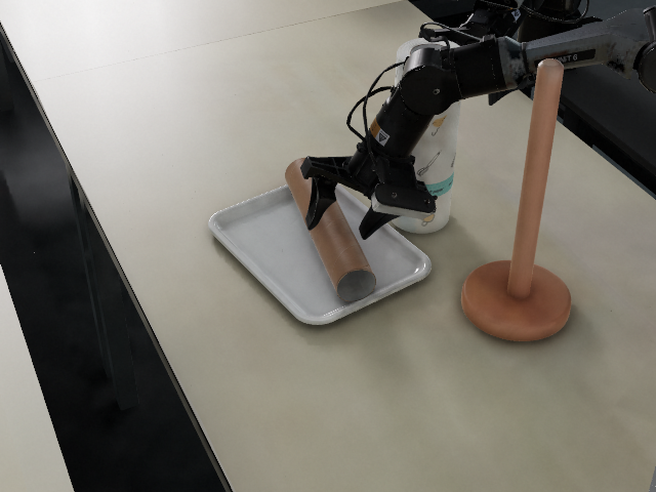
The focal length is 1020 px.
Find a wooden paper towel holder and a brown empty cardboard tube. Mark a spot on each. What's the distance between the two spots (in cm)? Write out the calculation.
Wooden paper towel holder: at (526, 297), depth ≈ 120.9 cm
Brown empty cardboard tube: at (333, 238), depth ≈ 124.6 cm
Difference across the image ≈ 23.8 cm
Depth difference = 124.6 − 120.9 = 3.7 cm
Distance = √(difference across the image² + depth difference²) = √(23.8² + 3.7²) = 24.1 cm
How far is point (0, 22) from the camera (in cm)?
183.5
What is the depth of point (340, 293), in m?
1.229
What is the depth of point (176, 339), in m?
1.184
